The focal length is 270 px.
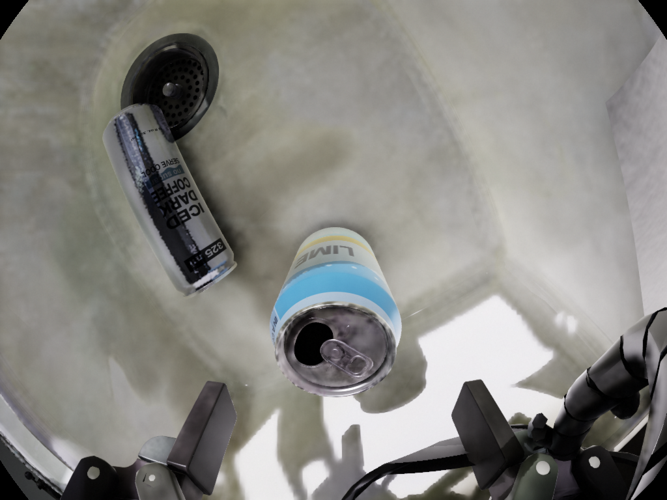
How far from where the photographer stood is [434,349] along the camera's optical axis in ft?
0.638

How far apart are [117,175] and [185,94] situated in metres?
0.108

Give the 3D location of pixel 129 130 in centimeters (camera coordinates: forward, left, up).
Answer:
(14.4, 14.7, 8.6)

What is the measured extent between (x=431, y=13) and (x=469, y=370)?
236mm

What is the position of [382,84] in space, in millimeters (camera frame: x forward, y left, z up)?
(184, -38, 129)

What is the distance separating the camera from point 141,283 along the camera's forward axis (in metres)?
0.221

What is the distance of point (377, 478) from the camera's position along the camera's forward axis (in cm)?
8.5

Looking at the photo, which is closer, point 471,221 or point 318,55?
point 318,55

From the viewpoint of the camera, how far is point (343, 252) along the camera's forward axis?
14.9 centimetres

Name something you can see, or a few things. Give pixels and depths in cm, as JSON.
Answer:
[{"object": "sink strainer", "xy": [180, 74], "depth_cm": 19.6}, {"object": "coffee can", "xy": [184, 214], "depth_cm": 17.0}, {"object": "drink can", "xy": [350, 343], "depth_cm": 11.5}]

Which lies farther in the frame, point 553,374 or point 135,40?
point 135,40

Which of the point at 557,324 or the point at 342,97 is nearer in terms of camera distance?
the point at 557,324

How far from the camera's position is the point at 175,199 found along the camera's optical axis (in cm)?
16.6

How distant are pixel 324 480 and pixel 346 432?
0.041 meters

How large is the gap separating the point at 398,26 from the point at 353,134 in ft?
0.331

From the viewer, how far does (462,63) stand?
0.125 metres

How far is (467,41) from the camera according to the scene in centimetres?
10.5

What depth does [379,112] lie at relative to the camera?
191 mm
